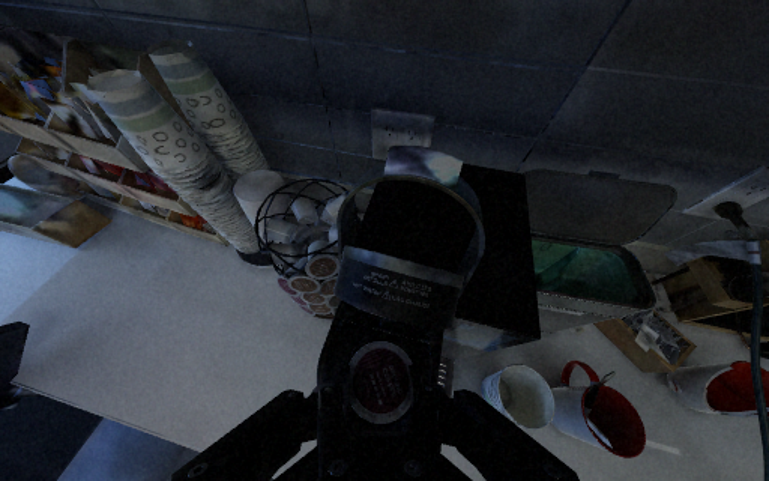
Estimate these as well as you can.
* **which closer to hand, the coffee pod at column 323, row 265 or the bin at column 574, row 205:** coffee pod
* **fingertip approach distance the coffee pod basket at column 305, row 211 (metres):** 0.225
* **fingertip-to-coffee pod basket lateral offset (metres):** 0.144 to the left
